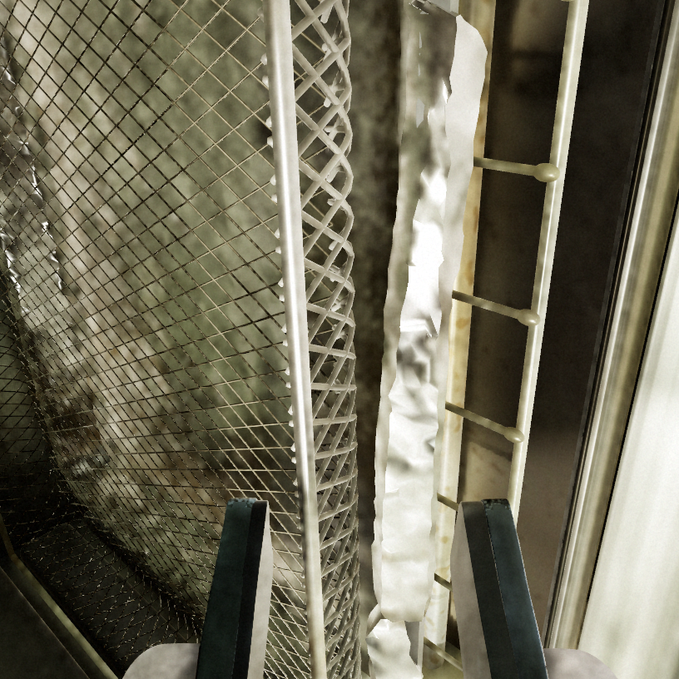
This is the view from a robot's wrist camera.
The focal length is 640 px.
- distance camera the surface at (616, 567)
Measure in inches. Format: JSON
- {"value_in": 8.7}
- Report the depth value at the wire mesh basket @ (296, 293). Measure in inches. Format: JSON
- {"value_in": 3.5}
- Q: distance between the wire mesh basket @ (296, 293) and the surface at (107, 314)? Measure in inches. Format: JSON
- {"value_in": 8.0}
